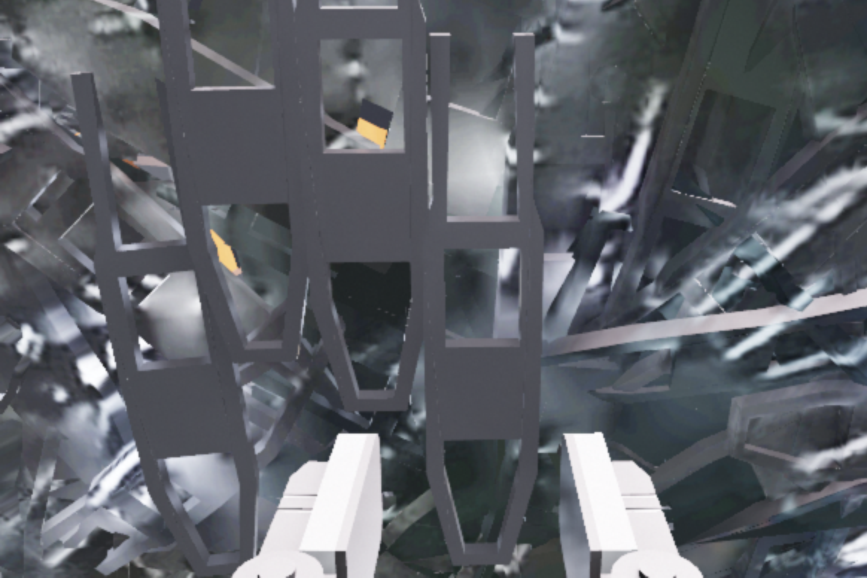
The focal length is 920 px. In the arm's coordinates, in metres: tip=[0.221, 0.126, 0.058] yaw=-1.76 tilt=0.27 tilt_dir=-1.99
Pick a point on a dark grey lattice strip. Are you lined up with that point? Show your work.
Dark grey lattice strip: at (252, 140)
Going straight down, the gripper lands at: (443, 438)
Gap right in the picture ~ -0.031 m
Gap up in the picture ~ 0.058 m
Picture right, in the arm's axes = (cos(yaw), sin(yaw)) = (cos(-1.76), sin(-1.76)) = (-0.188, -0.982)
Picture up, in the arm's axes = (-sin(yaw), cos(yaw)) = (0.982, -0.188)
Move = gap right * picture right + gap up * picture up = -0.031 * (-0.188, -0.982) + 0.058 * (0.982, -0.188) = (0.063, 0.020) m
Target = tip + move = (0.221, 0.126) + (0.063, 0.020) = (0.284, 0.146) m
Length of the move = sqrt(0.063**2 + 0.020**2) = 0.066 m
Lined up (within 0.02 m)? 0.066 >= 0.02, so no
